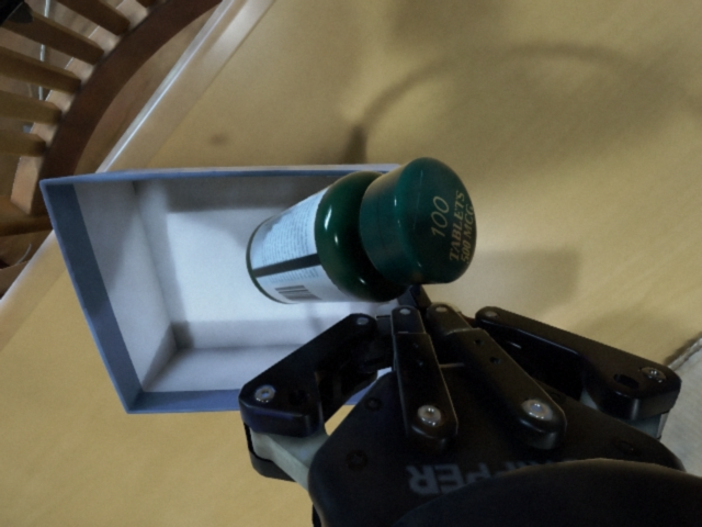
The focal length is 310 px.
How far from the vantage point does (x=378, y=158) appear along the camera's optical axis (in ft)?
0.678

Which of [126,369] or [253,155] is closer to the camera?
[126,369]

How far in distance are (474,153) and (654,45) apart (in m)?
0.123

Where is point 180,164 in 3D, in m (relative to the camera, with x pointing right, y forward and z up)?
(-0.112, 0.201, 0.065)

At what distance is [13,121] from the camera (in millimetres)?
857

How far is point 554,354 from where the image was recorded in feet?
0.343

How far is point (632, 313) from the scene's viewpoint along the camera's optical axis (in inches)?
10.28

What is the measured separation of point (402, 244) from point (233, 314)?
0.161 meters

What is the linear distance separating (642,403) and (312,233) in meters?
0.106

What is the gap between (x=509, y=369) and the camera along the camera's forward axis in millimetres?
86

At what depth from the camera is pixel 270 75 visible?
186 millimetres

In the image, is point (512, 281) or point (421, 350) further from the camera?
point (512, 281)

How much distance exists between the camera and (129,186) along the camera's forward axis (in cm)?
17.2

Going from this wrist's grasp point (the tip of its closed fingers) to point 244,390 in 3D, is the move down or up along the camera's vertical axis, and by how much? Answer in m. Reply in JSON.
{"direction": "down", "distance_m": 0.019}

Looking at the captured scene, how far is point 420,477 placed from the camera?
6.5cm

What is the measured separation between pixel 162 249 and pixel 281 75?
0.129 m

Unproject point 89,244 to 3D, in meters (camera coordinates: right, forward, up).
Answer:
(-0.123, 0.144, 0.009)

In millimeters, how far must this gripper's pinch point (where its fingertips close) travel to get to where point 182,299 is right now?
143

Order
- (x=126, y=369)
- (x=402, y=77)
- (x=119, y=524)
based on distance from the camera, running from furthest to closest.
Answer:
(x=119, y=524)
(x=402, y=77)
(x=126, y=369)

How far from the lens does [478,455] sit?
69 millimetres

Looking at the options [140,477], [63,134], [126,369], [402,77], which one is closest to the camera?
[126,369]

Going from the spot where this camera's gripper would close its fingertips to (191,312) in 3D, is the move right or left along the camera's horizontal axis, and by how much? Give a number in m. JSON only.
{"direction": "left", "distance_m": 0.137}

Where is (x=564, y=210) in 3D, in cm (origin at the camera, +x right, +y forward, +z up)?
(15.7, 22.6, 3.9)

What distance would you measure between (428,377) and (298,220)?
7.2 cm

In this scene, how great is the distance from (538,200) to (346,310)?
0.523 feet

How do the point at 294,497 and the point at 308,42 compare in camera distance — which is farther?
the point at 294,497

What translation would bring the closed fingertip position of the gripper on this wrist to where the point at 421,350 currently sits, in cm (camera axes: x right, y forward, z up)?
(-0.7, -7.8, -1.0)
